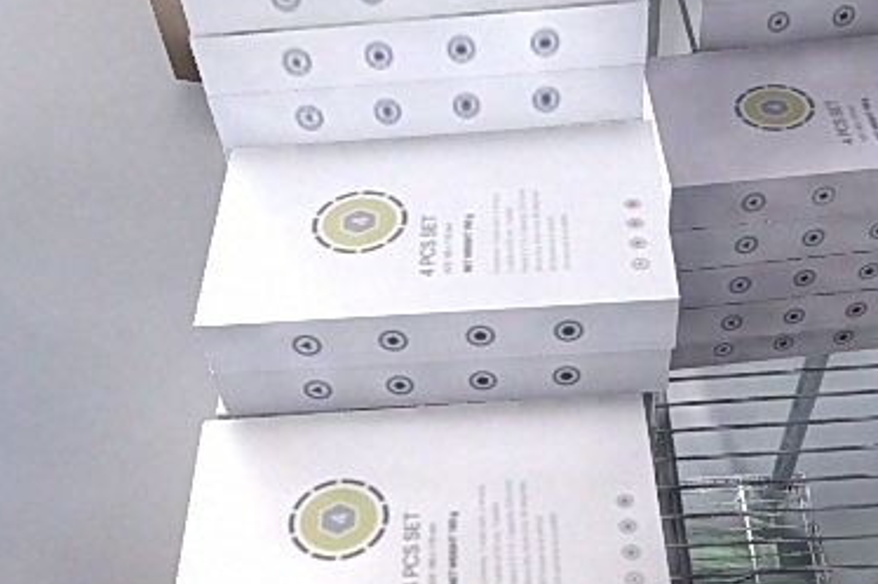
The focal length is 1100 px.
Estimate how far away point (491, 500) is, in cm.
44.3
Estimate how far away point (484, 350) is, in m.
0.448
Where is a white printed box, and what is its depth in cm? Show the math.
Position in the image: (247, 390)
Endpoints: (218, 394), (668, 369)
Size in pixels = √((668 − 218)² + (394 − 369)²) = 451 px
Physical size ≈ 19.1 cm
Distance from the camera = focal length × physical size / size in pixels = 1100 × 19.1 / 451 = 46.6 cm
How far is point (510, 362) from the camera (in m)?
0.455
